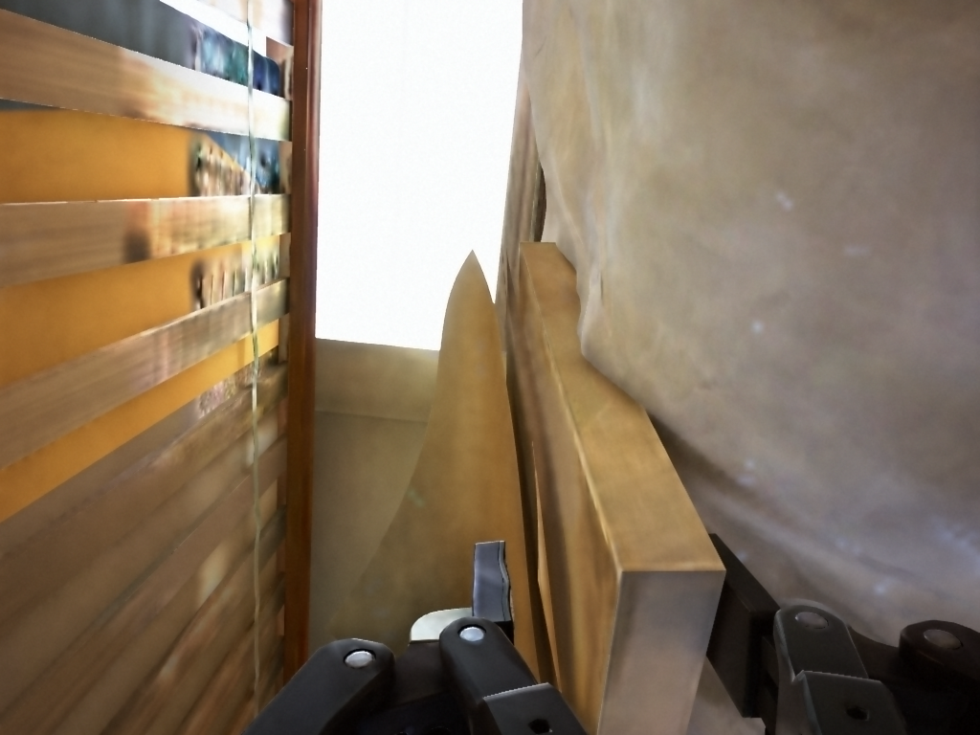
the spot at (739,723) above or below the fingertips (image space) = below
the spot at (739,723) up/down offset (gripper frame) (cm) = down: 5.4
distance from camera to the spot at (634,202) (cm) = 16.7
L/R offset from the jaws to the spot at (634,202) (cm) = right: 1.1
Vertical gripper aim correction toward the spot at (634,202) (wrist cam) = up
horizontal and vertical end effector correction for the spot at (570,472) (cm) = left: 0.3 and up: 1.9
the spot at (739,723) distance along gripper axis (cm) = 1.8
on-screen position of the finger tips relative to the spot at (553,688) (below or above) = above
